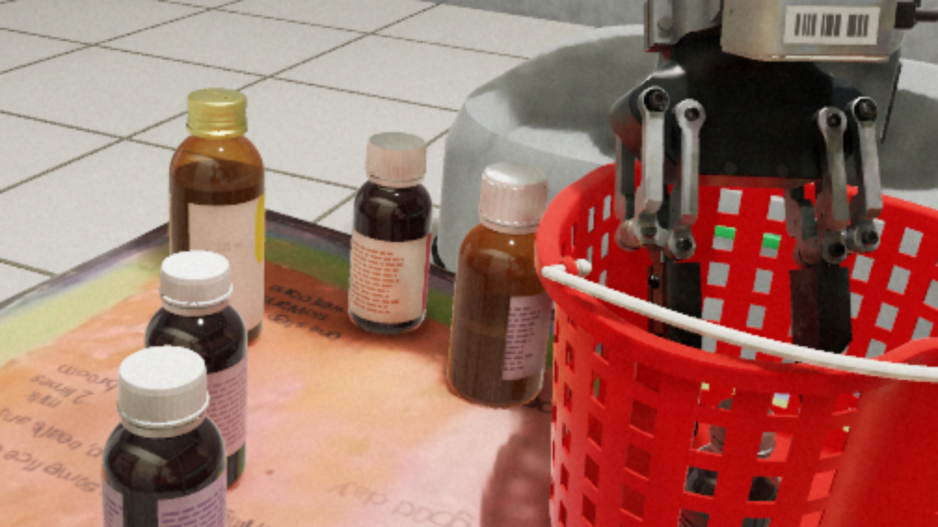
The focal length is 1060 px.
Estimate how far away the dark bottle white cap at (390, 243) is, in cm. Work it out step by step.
Real span ≈ 8.3 cm
Edge pixels: (386, 334), (393, 188)
Apparent span = sqrt((393 - 386)^2 + (334 - 188)^2) = 146 px
Distance = focal length * real span / apparent span = 1060 * 8.3 / 146 = 60.3 cm
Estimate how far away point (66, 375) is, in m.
0.524
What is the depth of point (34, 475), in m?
0.449
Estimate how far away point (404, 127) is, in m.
1.723
